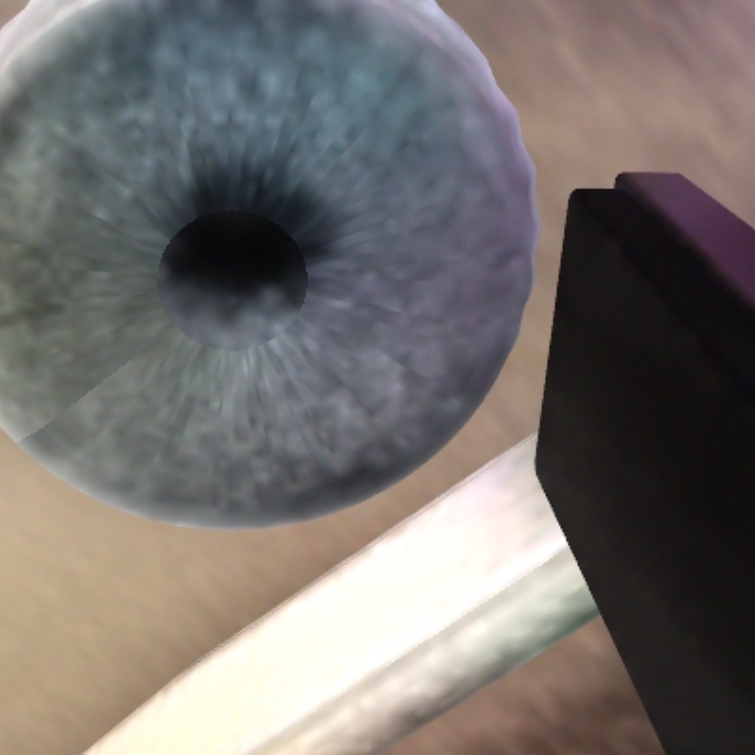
Determine the axial distance between the fingertips and the ribbed round knob at (302,246). Reply in plain English.

Ignoring sideways offset, the ribbed round knob at (302,246) is ahead of the fingertips along the approach axis by 0.008 meters.

Determine the axial distance between the fingertips and point (155,2). Reply in plain English.

Ignoring sideways offset, point (155,2) is ahead of the fingertips along the approach axis by 0.008 meters.

Determine the axial distance between the fingertips and point (176,8). Reply in plain English.

Ignoring sideways offset, point (176,8) is ahead of the fingertips along the approach axis by 0.008 meters.

Determine the axial distance between the fingertips and point (306,467). Reply in plain English.

Ignoring sideways offset, point (306,467) is ahead of the fingertips along the approach axis by 0.008 meters.

